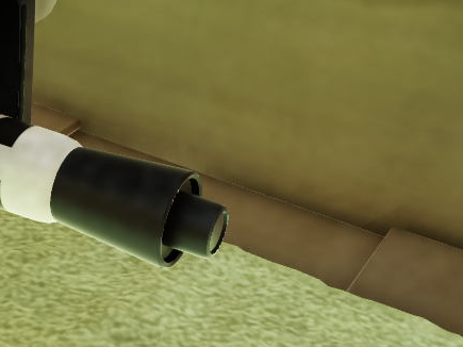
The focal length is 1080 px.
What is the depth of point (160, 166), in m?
0.195
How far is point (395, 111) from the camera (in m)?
0.286
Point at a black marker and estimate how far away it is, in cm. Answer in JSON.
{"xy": [32, 157], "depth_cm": 19.8}
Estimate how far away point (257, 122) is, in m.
0.310
